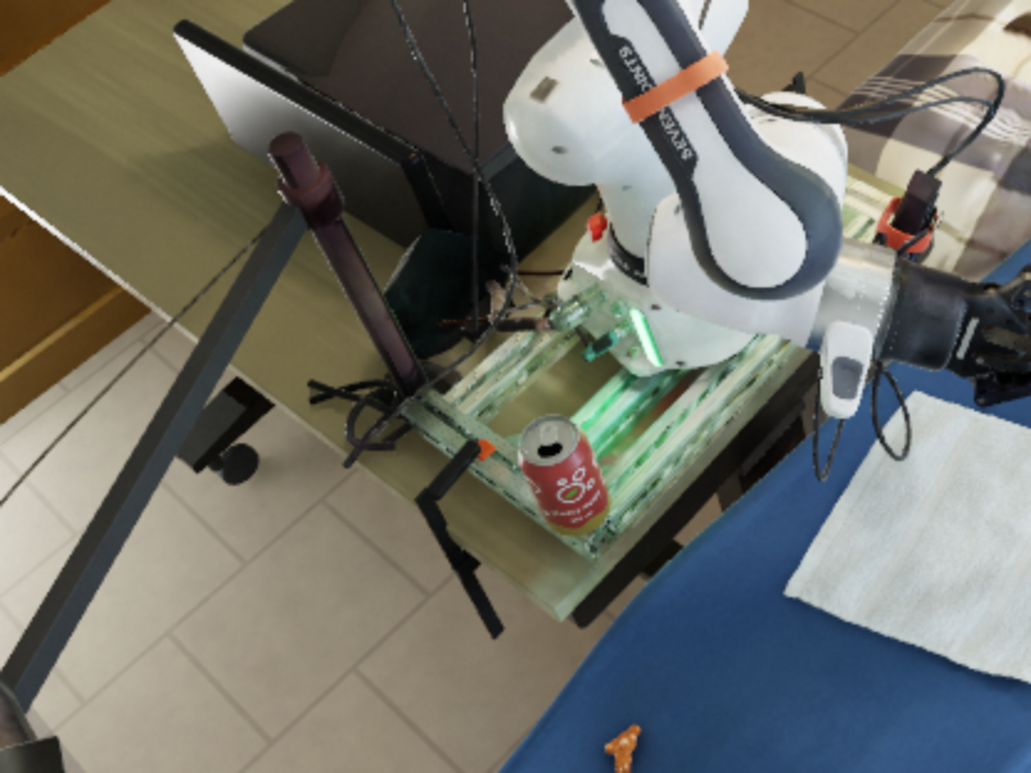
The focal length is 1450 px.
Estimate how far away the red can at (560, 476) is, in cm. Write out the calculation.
Real span ≈ 6.4 cm
Edge pixels: (530, 490), (597, 460)
Apparent span = sqrt((597 - 530)^2 + (490 - 460)^2) = 73 px
Distance = focal length * real span / apparent span = 1450 * 6.4 / 73 = 127.1 cm
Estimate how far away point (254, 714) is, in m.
2.223
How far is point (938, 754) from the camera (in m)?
1.085
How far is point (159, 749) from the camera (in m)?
2.210
